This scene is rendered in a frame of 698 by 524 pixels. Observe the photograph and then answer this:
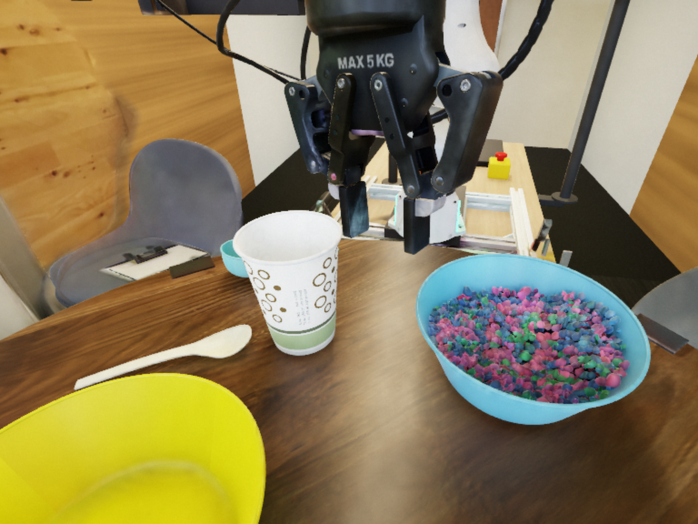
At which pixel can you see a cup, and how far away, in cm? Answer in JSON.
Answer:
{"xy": [291, 275], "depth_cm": 28.8}

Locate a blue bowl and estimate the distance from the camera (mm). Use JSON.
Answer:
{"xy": [450, 287], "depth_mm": 350}

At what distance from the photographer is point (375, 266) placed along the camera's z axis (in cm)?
46.7

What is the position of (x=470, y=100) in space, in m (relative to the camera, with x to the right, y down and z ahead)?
(0.057, -0.076, 0.168)

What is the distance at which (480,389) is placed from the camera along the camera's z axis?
0.797ft

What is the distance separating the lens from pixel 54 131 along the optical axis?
166.0 cm

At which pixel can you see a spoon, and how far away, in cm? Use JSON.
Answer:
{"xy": [234, 342], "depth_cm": 36.8}

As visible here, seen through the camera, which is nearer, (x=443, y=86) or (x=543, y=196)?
(x=443, y=86)

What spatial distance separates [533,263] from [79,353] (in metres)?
0.440

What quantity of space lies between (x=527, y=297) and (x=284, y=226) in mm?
241

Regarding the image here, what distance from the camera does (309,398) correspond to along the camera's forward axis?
1.023 ft

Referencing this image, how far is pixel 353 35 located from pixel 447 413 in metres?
0.269

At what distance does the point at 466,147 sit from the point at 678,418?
11.22 inches

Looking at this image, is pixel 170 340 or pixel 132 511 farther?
pixel 170 340

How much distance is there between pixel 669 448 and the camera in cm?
25.0

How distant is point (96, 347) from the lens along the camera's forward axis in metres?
0.380

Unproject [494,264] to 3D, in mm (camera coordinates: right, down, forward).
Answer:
(147, 2, 357)

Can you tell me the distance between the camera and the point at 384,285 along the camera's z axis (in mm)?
433

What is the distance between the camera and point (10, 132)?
4.932ft

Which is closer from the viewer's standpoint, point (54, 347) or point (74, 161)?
point (54, 347)
